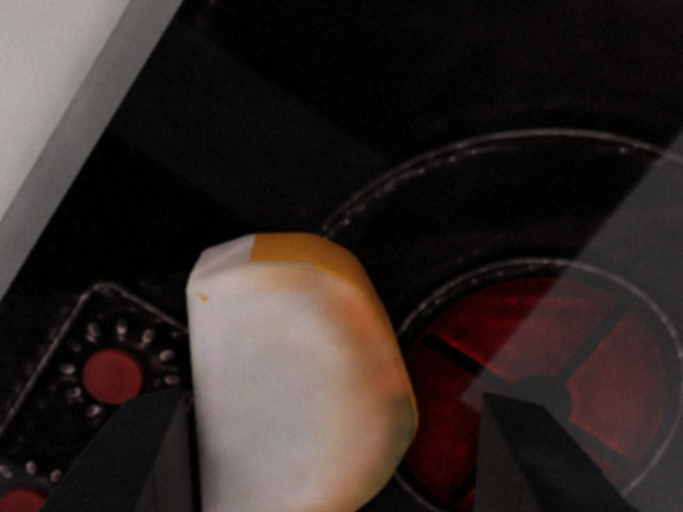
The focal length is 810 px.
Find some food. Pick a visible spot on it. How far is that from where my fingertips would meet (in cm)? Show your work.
Where the fingertips would meet: at (333, 454), depth: about 14.4 cm
Food: at (273, 472), depth: about 14.4 cm
Ahead = object depth - fingertip depth = 14.4 - 14.4 = 0.0 cm
Right of the fingertips: about -1.1 cm
Down from the fingertips: about 0.3 cm
Straight-line distance = sqrt(ahead^2 + right^2 + down^2) = sqrt(0.0^2 + (-1.1)^2 + 0.3^2) = 1.1 cm
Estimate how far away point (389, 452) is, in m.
0.143
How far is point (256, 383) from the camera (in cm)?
13.8
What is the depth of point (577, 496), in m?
0.108
